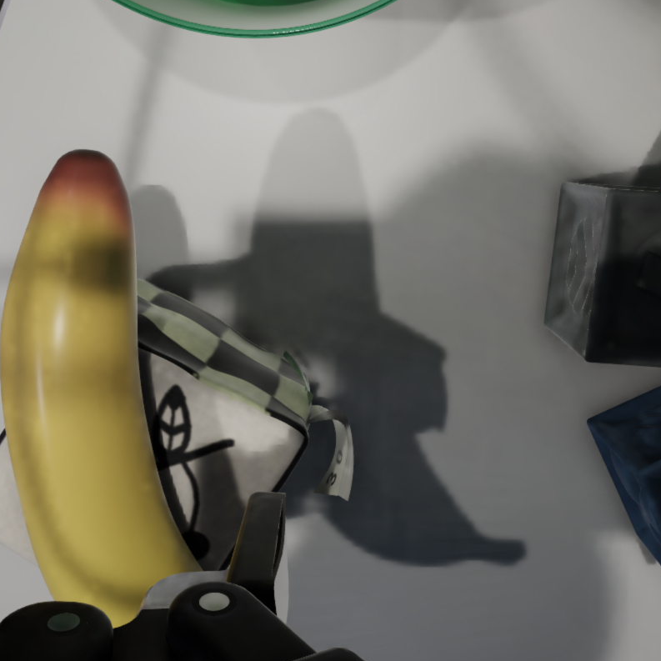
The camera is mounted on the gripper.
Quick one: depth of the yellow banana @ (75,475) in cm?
20.8

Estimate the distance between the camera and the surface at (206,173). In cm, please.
29.6

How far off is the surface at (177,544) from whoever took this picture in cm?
22.8

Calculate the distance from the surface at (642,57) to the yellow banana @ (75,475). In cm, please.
23.6

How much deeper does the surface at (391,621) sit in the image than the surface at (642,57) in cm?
4.6

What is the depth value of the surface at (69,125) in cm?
29.2

